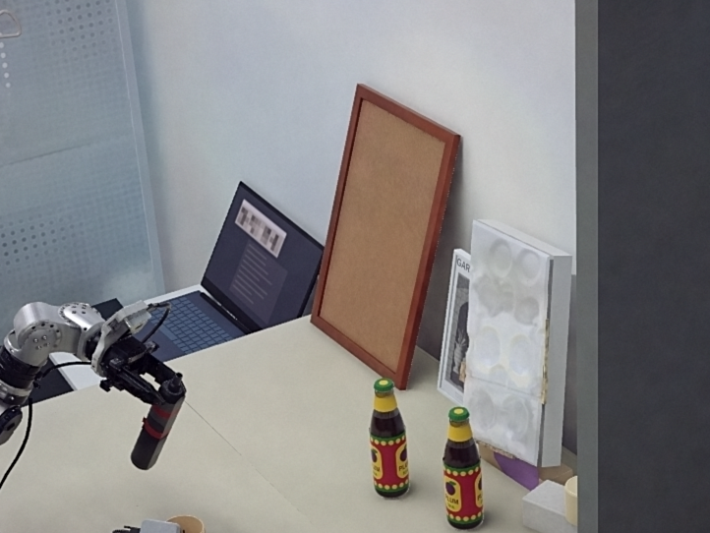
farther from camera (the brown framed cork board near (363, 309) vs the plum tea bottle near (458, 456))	brown framed cork board
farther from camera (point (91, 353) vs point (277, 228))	point (277, 228)
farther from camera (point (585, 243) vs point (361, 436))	point (361, 436)
